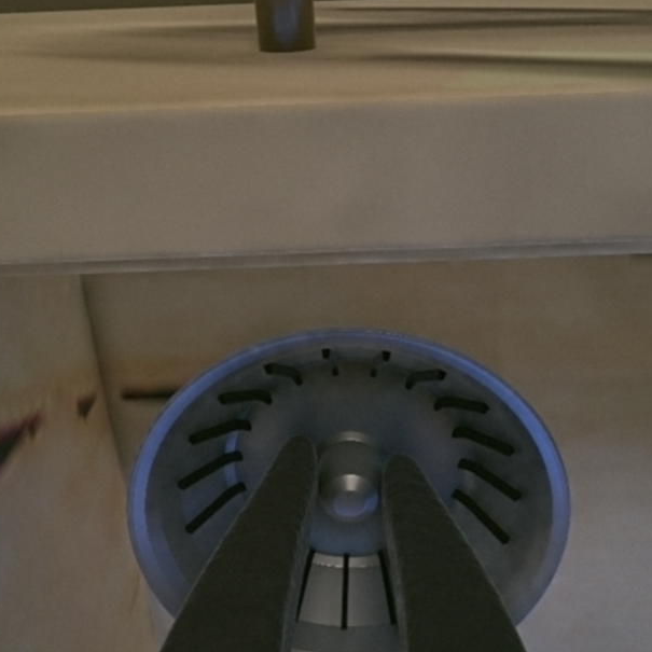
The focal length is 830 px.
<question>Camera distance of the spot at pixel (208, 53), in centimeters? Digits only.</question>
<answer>13.2</answer>
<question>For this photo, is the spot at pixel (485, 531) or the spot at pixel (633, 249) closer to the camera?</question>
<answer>spot at pixel (633, 249)</answer>
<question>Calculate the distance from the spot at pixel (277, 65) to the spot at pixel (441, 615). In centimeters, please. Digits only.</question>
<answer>8.0</answer>
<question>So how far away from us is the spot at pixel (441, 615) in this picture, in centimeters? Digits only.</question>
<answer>11.5</answer>
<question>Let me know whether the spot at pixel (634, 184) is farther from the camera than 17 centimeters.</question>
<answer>no</answer>
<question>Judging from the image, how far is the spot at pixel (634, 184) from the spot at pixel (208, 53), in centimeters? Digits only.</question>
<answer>7.0</answer>
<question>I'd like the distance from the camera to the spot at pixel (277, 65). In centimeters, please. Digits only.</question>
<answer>11.7</answer>
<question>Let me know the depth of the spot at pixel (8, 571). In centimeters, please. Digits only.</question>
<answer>17.2</answer>
